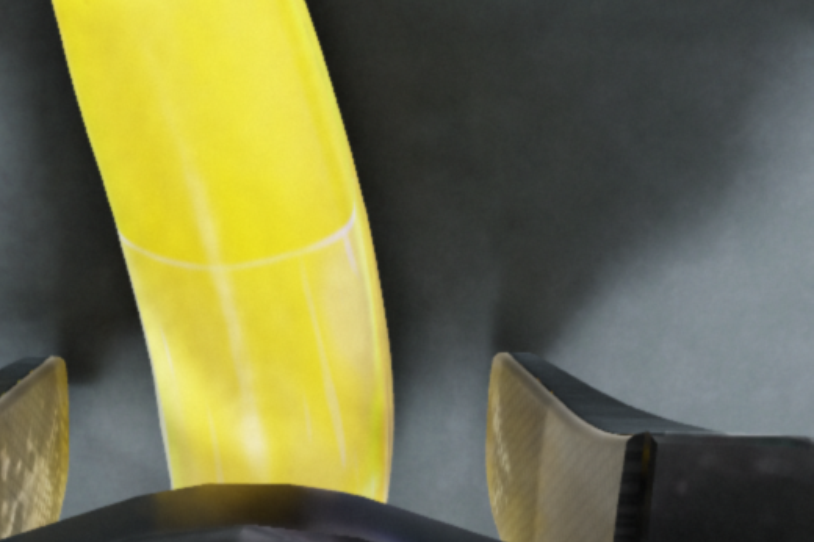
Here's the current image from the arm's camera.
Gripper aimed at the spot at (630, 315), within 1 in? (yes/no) No.
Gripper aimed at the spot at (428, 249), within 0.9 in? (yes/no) No.
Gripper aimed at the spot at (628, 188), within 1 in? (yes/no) No.
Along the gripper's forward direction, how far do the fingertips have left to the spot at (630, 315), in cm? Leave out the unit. 1.0
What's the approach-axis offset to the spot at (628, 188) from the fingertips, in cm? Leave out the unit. 0.5
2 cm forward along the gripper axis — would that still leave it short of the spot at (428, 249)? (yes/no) No.
